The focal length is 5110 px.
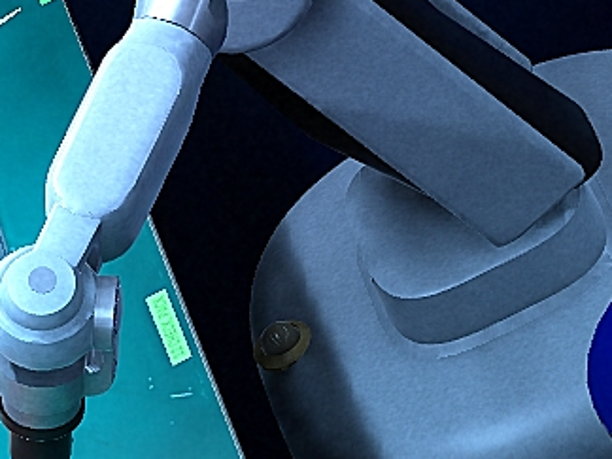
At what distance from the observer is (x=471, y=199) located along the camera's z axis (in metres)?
4.873

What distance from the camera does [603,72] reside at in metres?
5.171

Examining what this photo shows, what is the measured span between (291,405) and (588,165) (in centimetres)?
37.8

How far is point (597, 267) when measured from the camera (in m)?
4.947

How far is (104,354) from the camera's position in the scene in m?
3.944

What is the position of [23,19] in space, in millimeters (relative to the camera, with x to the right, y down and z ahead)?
(-262, -195, 4747)

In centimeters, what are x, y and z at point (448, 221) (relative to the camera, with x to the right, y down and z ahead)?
(13.9, -0.7, 497.4)

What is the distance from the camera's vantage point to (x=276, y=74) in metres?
4.734

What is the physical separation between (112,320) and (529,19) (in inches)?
73.12

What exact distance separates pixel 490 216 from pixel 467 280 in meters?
0.068

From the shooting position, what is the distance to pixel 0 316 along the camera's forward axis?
3.902m

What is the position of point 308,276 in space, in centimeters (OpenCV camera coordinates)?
(0.3, 4.7, 512.0)

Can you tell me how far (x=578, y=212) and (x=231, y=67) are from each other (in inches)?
15.38

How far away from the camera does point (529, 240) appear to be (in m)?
4.910

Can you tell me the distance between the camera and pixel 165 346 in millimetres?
4337

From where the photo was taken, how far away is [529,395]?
4876mm
